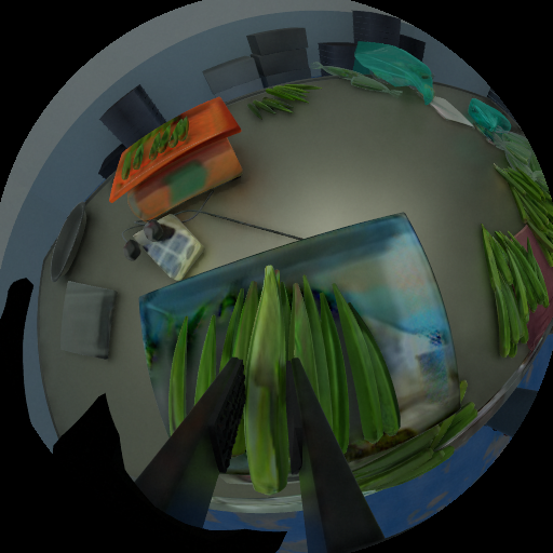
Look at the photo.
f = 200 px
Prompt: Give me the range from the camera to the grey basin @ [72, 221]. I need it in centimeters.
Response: ~56.9 cm

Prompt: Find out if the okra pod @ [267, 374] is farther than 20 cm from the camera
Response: no

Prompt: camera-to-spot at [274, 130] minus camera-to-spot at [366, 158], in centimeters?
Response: ~7.3 cm

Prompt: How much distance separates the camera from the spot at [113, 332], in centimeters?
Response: ~34.7 cm

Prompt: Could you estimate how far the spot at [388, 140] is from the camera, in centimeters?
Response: ~34.5 cm

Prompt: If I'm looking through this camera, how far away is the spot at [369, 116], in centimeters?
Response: ~38.0 cm

